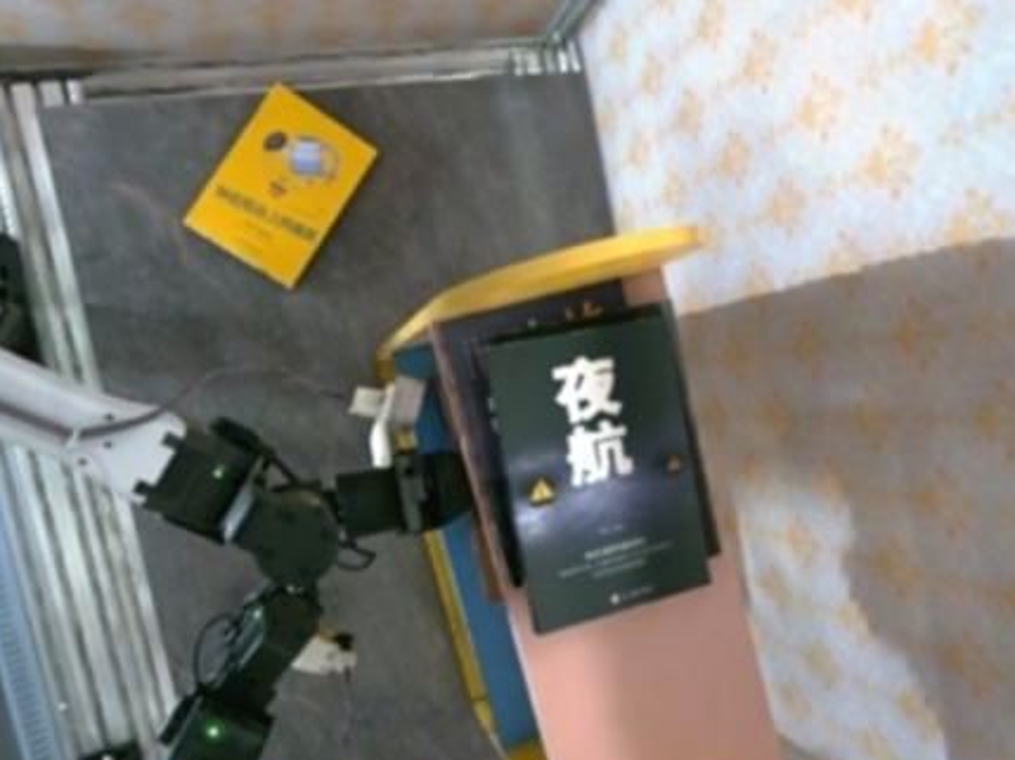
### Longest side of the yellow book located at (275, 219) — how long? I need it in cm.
21.2 centimetres.

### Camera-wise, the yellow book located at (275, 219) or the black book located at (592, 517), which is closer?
The black book.

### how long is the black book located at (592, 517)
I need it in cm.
21.0 centimetres.

